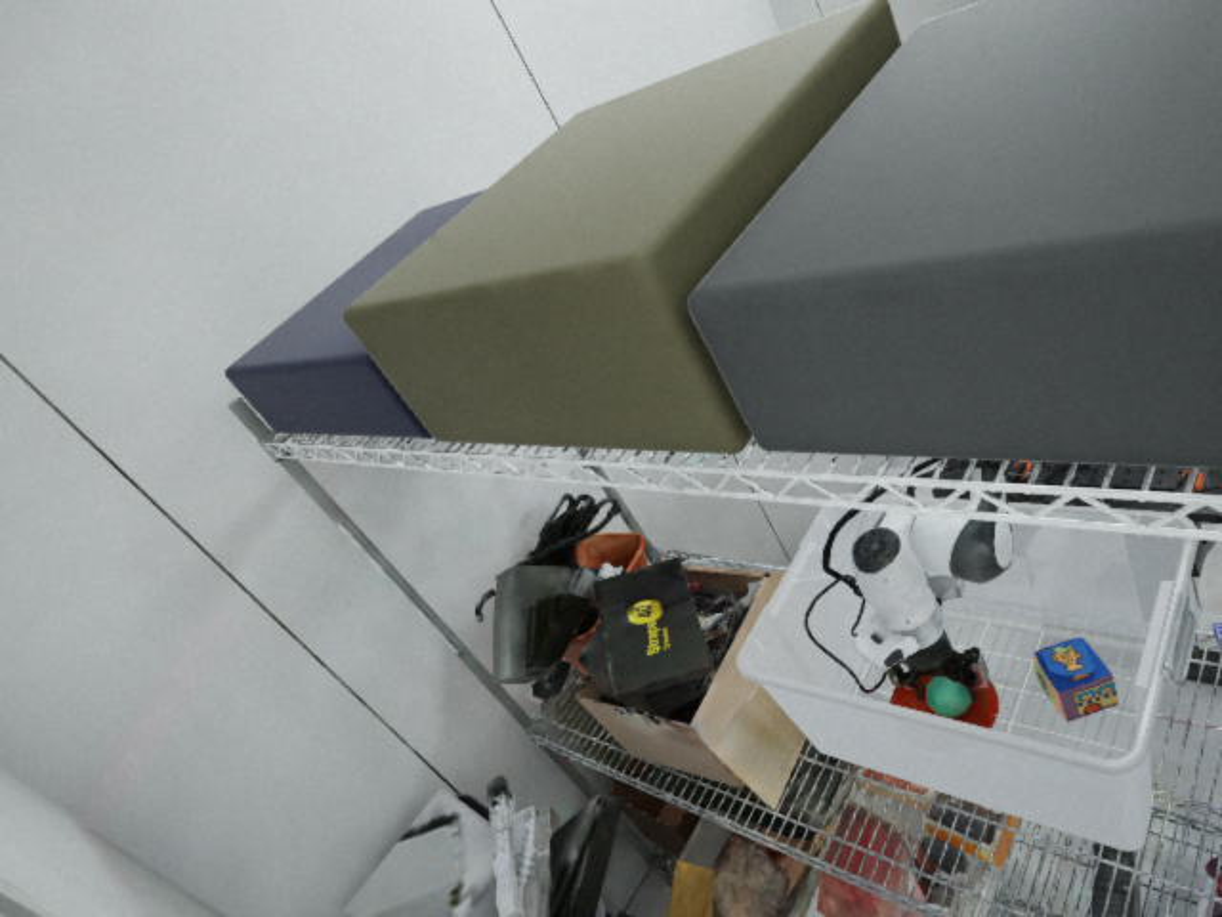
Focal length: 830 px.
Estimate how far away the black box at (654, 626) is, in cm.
141.2
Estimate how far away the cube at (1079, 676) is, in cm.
114.3
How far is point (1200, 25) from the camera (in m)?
0.514
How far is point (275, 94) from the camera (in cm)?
140.7
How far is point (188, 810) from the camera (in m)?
1.380
